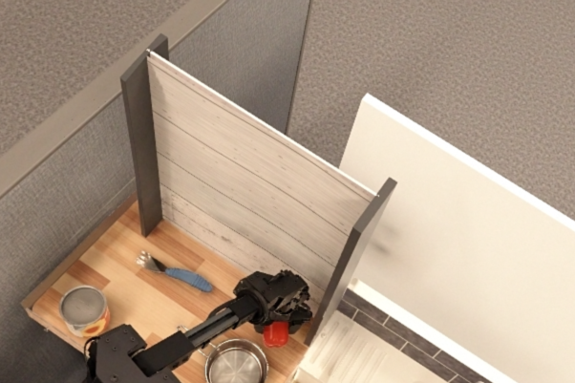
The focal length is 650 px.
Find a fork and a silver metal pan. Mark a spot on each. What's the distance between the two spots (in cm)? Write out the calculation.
Fork: at (204, 287), depth ≈ 108.1 cm
Silver metal pan: at (245, 365), depth ≈ 104.5 cm
Gap in the image plane ≈ 14.4 cm
Depth gap = 108.1 - 104.5 = 3.6 cm
Total distance = √(gap in the image plane² + depth gap²) = √(14.4² + 3.6²) = 14.8 cm
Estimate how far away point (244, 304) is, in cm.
81.5
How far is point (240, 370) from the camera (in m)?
1.039
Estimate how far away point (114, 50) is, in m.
2.027
